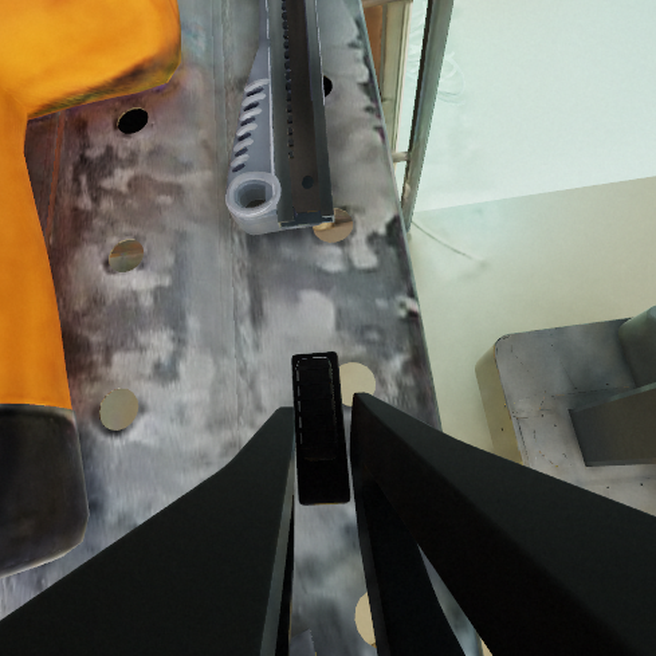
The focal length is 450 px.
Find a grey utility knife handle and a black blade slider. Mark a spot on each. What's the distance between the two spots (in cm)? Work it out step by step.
Grey utility knife handle: at (254, 156), depth ≈ 14.0 cm
Black blade slider: at (332, 472), depth ≈ 8.6 cm
Difference in the image plane ≈ 8.3 cm
Depth difference = 14.0 − 8.6 = 5.4 cm
Total distance = √(difference in the image plane² + depth difference²) = √(8.3² + 5.4²) = 9.9 cm
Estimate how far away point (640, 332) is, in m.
0.95
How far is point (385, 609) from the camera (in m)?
0.06
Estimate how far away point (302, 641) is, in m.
0.10
